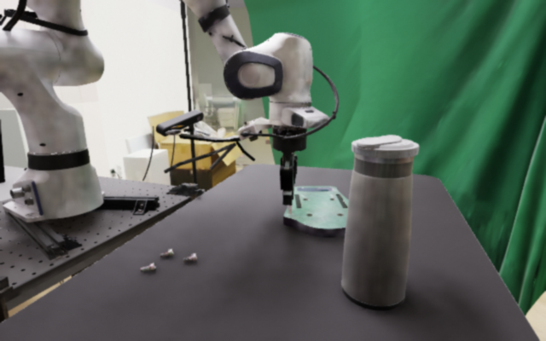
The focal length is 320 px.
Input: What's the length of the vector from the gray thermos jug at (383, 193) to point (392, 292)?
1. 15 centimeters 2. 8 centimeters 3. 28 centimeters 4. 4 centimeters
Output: 1
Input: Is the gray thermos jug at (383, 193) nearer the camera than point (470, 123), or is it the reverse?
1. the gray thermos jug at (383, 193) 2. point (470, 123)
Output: 1
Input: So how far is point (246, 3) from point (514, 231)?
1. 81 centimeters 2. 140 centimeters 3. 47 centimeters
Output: 2
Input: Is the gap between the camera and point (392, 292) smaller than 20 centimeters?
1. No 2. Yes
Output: 1
